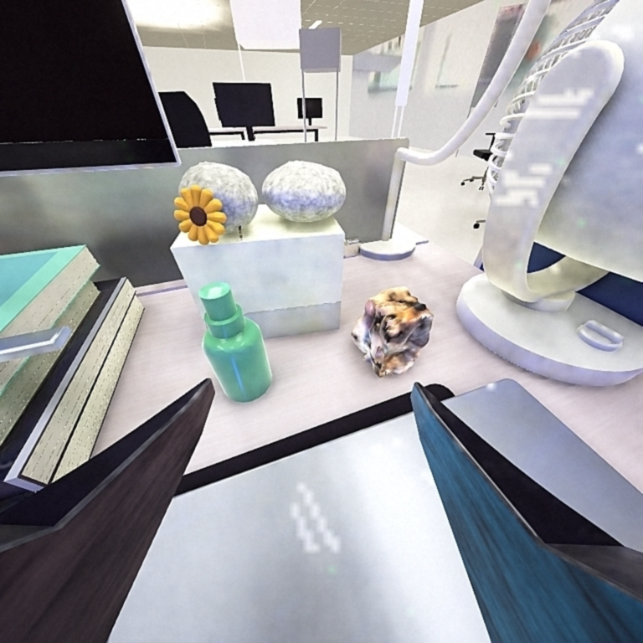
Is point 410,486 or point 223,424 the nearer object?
point 410,486

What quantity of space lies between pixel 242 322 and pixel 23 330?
161mm

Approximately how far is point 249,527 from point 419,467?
115 mm

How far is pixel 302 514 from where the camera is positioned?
0.145m

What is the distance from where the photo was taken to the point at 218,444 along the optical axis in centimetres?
19.5

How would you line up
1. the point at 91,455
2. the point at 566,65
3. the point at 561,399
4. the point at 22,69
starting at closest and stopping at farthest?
the point at 22,69
the point at 566,65
the point at 91,455
the point at 561,399

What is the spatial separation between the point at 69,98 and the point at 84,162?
28 mm

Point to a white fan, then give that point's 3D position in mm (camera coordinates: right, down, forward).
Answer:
(544, 179), at (157, -100, 166)

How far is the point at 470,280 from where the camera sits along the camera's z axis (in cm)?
33.1

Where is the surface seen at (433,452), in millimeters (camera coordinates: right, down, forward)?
(40, 47, 85)

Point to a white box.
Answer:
(318, 320)

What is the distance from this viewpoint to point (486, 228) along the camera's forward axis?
22.4 cm

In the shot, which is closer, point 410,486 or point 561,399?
point 410,486

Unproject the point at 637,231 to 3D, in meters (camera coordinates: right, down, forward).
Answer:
(0.200, -0.057, 0.150)

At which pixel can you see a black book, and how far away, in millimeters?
(44, 414), 166 millimeters

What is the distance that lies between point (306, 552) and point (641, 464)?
0.850ft

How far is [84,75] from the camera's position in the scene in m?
0.118

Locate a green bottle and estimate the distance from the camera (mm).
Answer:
(245, 379), 200 mm

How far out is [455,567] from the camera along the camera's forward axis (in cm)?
12.7

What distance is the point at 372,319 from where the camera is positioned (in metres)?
0.231

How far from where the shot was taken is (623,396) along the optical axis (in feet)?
0.735
